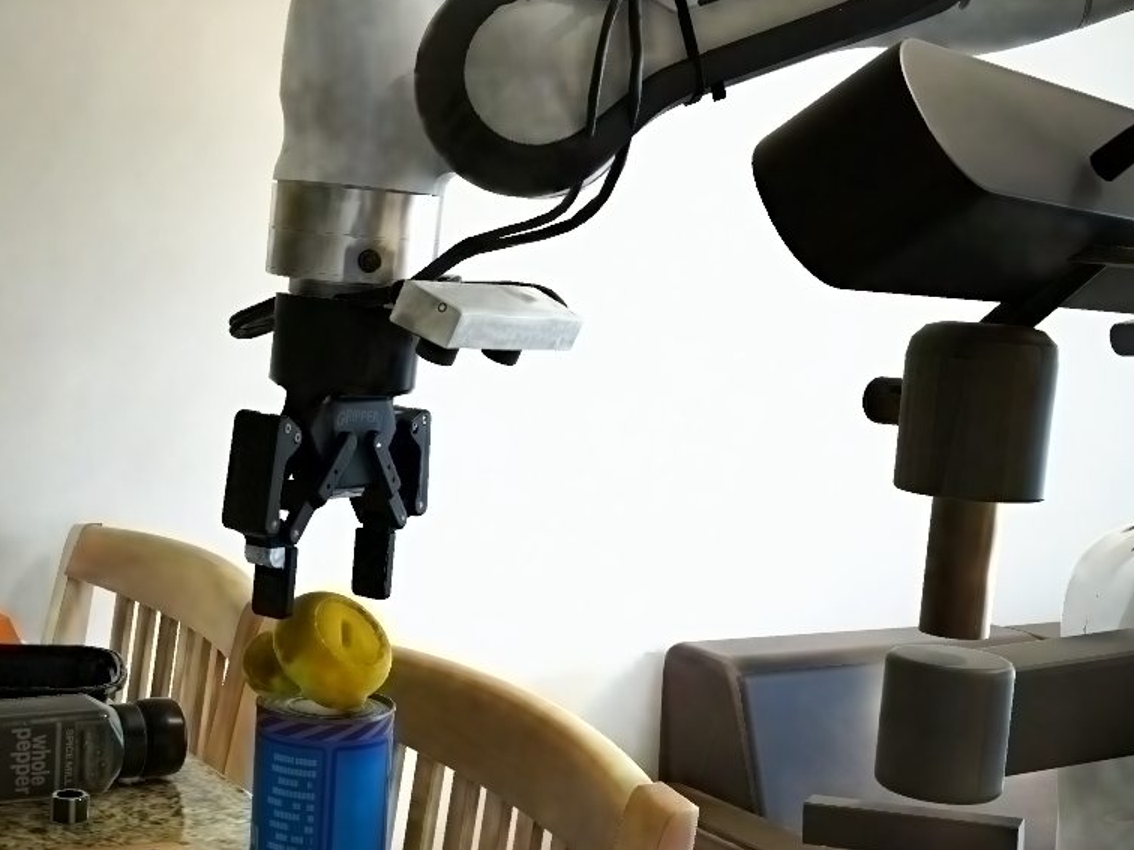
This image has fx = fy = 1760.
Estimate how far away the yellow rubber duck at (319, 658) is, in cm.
93.6
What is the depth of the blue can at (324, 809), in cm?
94.5
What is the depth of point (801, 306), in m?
2.304
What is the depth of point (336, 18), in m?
0.847
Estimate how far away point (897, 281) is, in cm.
30.3
